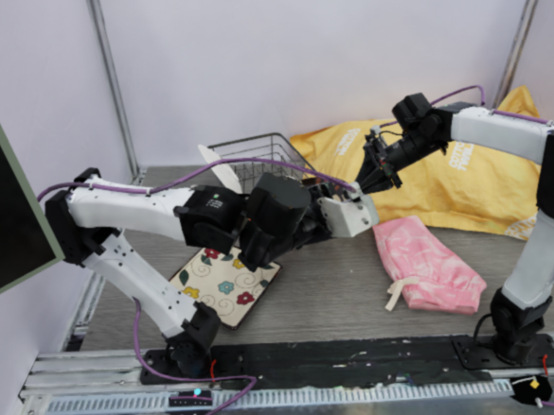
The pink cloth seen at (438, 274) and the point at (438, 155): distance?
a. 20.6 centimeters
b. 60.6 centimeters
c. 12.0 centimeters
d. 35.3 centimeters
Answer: d.
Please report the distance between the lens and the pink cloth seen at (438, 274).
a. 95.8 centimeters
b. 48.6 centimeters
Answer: a.
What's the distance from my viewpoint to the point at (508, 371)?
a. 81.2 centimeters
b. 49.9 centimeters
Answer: a.
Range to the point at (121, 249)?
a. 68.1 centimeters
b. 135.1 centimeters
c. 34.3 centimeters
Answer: a.
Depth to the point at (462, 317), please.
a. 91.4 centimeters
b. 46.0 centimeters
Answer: a.
